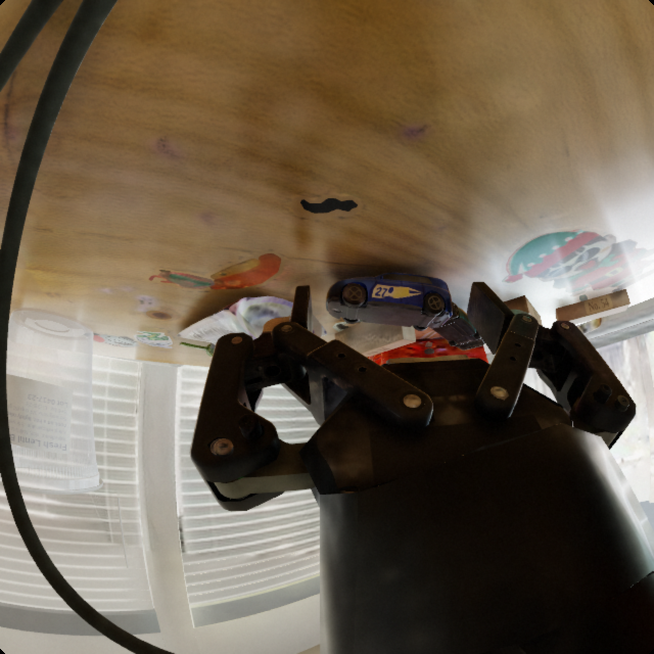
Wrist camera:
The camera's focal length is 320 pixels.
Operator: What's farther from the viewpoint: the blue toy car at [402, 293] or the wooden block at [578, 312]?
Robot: the wooden block
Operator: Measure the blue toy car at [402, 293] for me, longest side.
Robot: 65 mm
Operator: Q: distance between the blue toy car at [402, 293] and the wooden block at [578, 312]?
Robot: 196 mm
